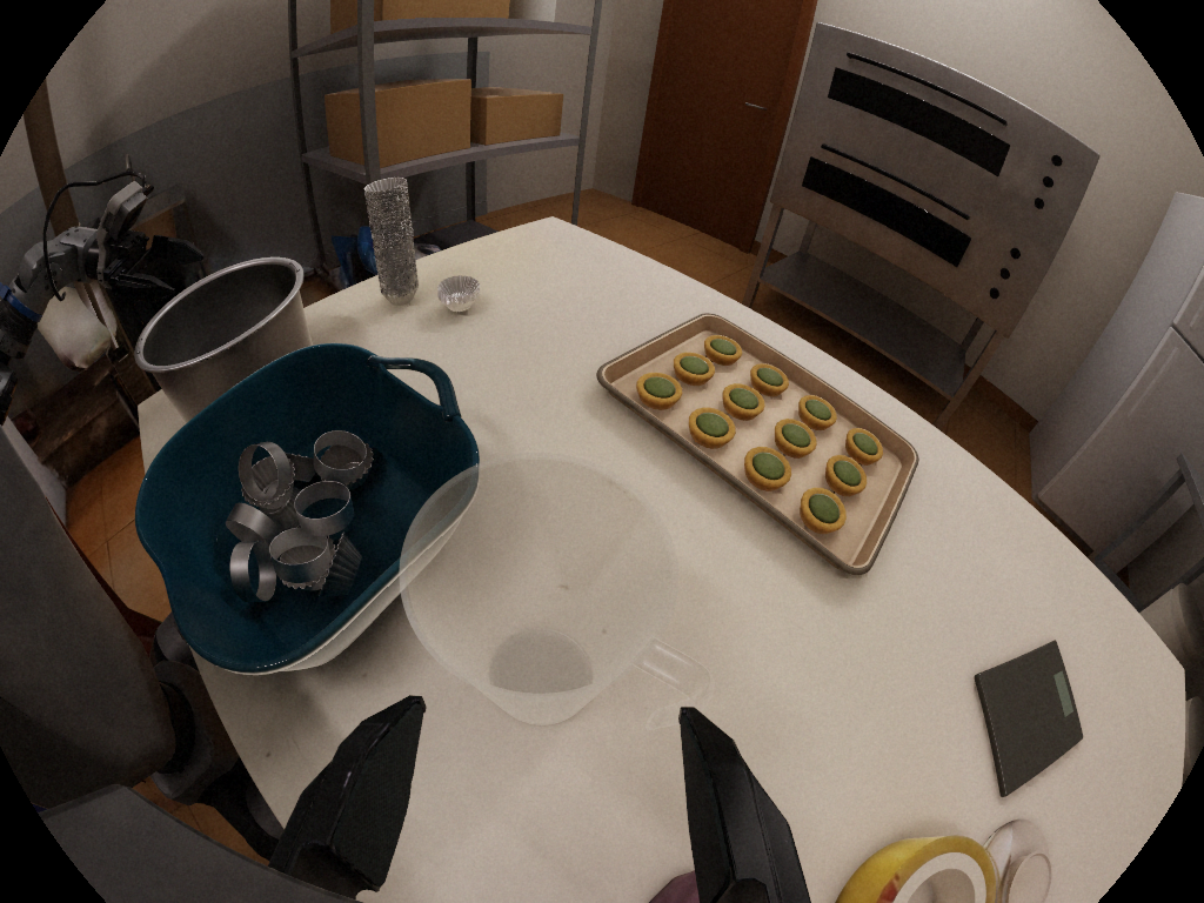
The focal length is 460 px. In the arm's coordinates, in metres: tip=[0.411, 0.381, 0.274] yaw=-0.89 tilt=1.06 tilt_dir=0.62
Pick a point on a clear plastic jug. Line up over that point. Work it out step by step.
Clear plastic jug: at (521, 534)
Spot straight below the gripper: (546, 756)
Offset right in the picture ≈ -0.018 m
Offset up in the picture ≈ 0.100 m
Picture right, in the arm's axes = (cos(yaw), sin(yaw)) = (cos(-0.89), sin(-0.89)) = (0.629, -0.777)
Picture up, in the arm's axes = (-sin(yaw), cos(yaw)) = (0.777, 0.629)
Move = offset right × picture right + offset up × picture up = -0.018 × (0.629, -0.777) + 0.100 × (0.777, 0.629) = (0.066, 0.077) m
New position = tip + move = (0.411, 0.381) + (0.066, 0.077) = (0.477, 0.458) m
Length of the move = √(0.066² + 0.077²) = 0.101 m
Lined up to begin with (within 0.02 m)? 0.101 ≥ 0.02, so no
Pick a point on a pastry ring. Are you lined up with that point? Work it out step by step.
Pastry ring: at (323, 523)
Spot straight below the gripper: (546, 756)
Offset right in the picture ≈ -0.176 m
Offset up in the picture ≈ 0.136 m
Picture right, in the arm's axes = (cos(yaw), sin(yaw)) = (cos(-0.89), sin(-0.89)) = (0.629, -0.777)
Picture up, in the arm's axes = (-sin(yaw), cos(yaw)) = (0.777, 0.629)
Move = offset right × picture right + offset up × picture up = -0.176 × (0.629, -0.777) + 0.136 × (0.777, 0.629) = (-0.005, 0.222) m
New position = tip + move = (0.411, 0.381) + (-0.005, 0.222) = (0.406, 0.603) m
Length of the move = √((-0.005)² + 0.222²) = 0.222 m
Lined up (within 0.02 m)? 0.222 ≥ 0.02, so no
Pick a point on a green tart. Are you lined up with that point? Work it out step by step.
Green tart: at (656, 396)
Spot straight below the gripper: (546, 756)
Offset right in the picture ≈ 0.089 m
Offset up in the picture ≈ 0.333 m
Picture right, in the arm's axes = (cos(yaw), sin(yaw)) = (cos(-0.89), sin(-0.89)) = (0.629, -0.777)
Picture up, in the arm's axes = (-sin(yaw), cos(yaw)) = (0.777, 0.629)
Move = offset right × picture right + offset up × picture up = 0.089 × (0.629, -0.777) + 0.333 × (0.777, 0.629) = (0.315, 0.140) m
New position = tip + move = (0.411, 0.381) + (0.315, 0.140) = (0.726, 0.521) m
Length of the move = √(0.315² + 0.140²) = 0.345 m
Lined up (within 0.02 m)? 0.345 ≥ 0.02, so no
